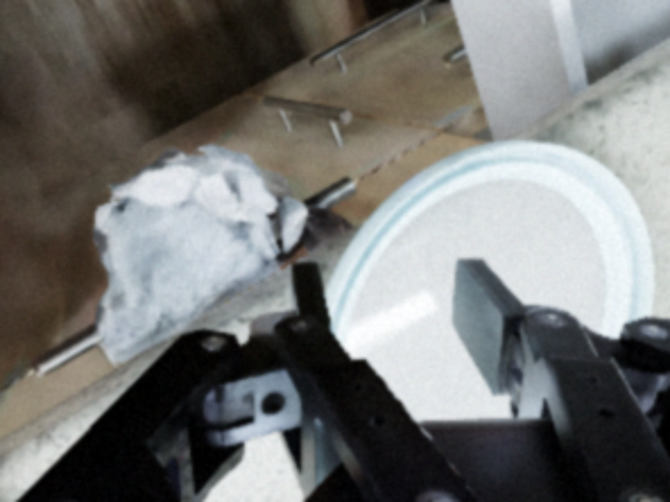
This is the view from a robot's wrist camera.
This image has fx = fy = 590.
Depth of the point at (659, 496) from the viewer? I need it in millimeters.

78

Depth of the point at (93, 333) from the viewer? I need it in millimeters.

311

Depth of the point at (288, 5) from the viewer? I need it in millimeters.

1069

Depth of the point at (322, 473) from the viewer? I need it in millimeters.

105

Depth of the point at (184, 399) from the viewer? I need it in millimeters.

100

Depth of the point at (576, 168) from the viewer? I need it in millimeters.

297

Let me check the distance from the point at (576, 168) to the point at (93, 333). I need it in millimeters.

260

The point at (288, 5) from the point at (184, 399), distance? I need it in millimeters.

1078

